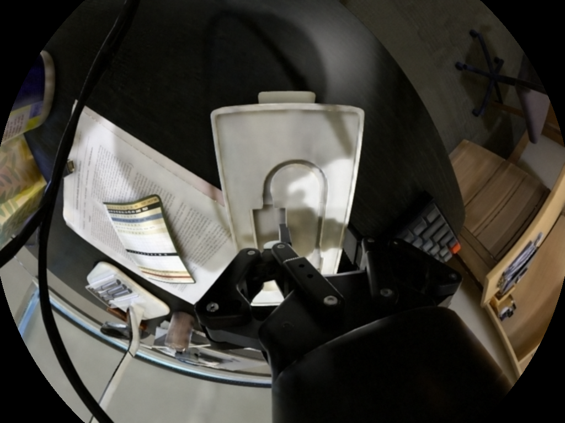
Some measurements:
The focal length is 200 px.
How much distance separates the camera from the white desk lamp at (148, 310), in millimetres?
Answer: 324 millimetres or so.
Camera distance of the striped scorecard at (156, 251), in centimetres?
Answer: That's 22.1 centimetres.
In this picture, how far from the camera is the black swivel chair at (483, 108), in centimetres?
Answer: About 65.9 centimetres from the camera.
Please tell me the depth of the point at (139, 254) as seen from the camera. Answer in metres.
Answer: I'd estimate 0.228 metres.
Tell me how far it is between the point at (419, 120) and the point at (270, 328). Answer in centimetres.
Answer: 22.8 centimetres or so.
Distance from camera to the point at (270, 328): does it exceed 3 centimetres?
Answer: yes
